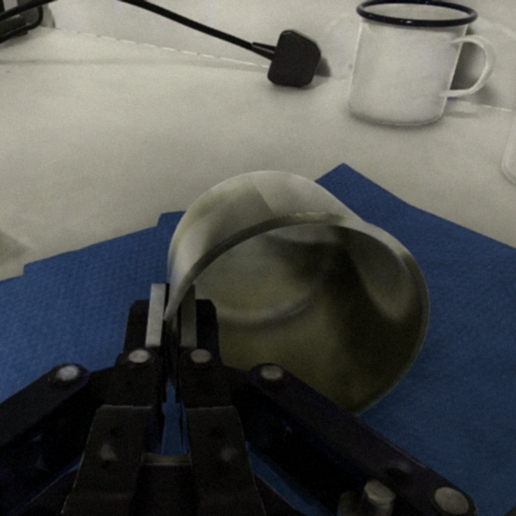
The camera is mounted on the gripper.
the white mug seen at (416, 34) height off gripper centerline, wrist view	Up: 62 mm.
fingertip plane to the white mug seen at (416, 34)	280 mm.
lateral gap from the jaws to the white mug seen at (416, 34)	Right: 179 mm.
